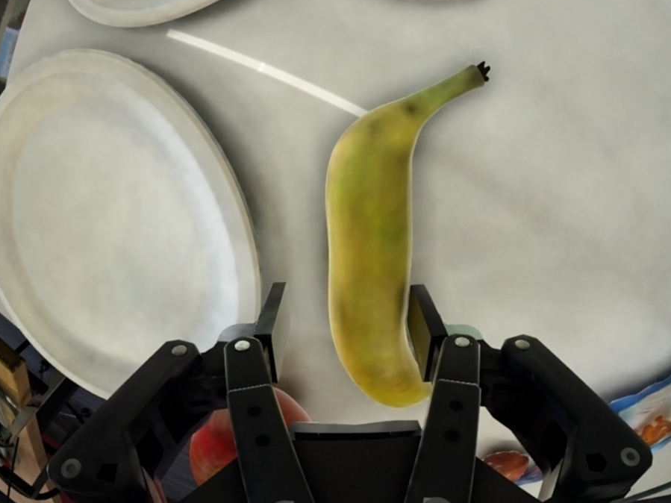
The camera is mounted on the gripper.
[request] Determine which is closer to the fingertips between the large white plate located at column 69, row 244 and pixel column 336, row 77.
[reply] Pixel column 336, row 77
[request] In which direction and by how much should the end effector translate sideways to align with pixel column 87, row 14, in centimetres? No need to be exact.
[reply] Left: 13 cm
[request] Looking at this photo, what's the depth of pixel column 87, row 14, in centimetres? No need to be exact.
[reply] 11 cm
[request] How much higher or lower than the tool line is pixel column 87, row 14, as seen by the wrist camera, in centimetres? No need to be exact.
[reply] Up: 14 cm
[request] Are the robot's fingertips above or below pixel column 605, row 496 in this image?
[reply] Above
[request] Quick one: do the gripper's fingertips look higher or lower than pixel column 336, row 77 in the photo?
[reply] Lower
